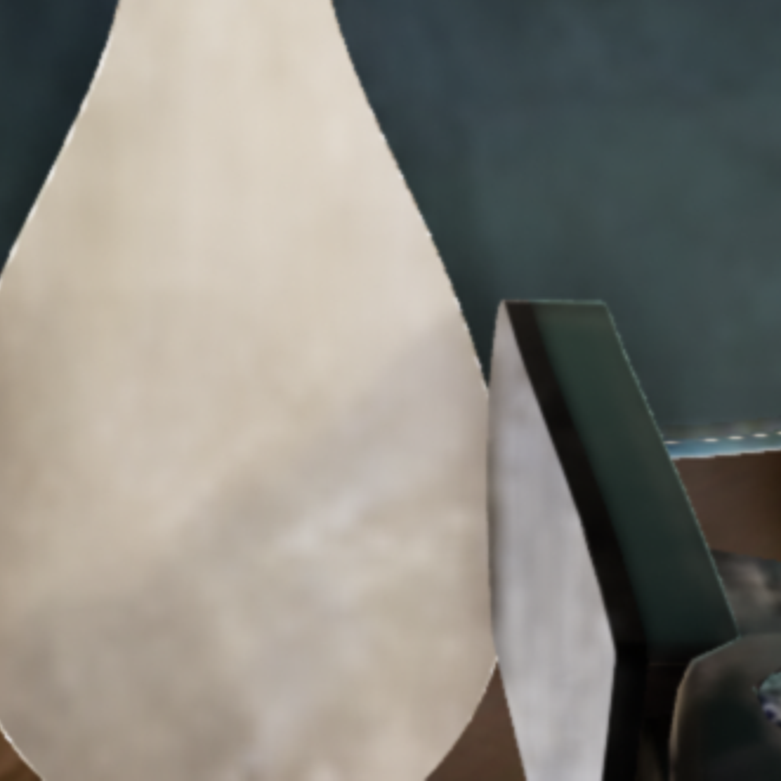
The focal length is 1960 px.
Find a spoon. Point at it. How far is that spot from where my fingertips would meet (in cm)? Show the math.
Where the fingertips would meet: pixel (227, 420), depth ≈ 13.3 cm
Spoon: pixel (300, 576), depth ≈ 13.4 cm
Ahead = object depth - fingertip depth = 13.4 - 13.3 = 0.1 cm
Right of the fingertips ≈ 0.5 cm
Down from the fingertips ≈ 1.1 cm
Distance = √(ahead² + right² + down²) = √(0.1² + 0.5² + 1.1²) = 1.2 cm
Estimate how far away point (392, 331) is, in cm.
13.3
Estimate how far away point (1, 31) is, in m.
0.15
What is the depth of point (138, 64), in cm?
12.9
